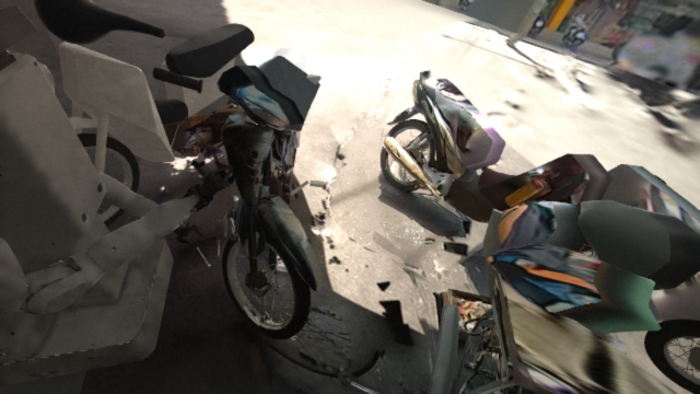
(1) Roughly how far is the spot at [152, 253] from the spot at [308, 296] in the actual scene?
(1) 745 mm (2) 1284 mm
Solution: (1) 745 mm
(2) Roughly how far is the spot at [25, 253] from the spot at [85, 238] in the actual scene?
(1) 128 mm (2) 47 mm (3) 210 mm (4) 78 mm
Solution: (1) 128 mm
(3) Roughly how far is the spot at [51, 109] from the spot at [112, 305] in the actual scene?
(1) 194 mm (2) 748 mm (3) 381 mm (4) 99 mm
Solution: (2) 748 mm
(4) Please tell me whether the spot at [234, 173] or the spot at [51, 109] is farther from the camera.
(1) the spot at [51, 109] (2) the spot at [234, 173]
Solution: (2) the spot at [234, 173]
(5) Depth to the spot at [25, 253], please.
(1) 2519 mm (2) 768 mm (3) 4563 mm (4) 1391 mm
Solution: (2) 768 mm
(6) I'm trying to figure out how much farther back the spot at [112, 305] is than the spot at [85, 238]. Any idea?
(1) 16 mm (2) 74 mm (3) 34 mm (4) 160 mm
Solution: (4) 160 mm
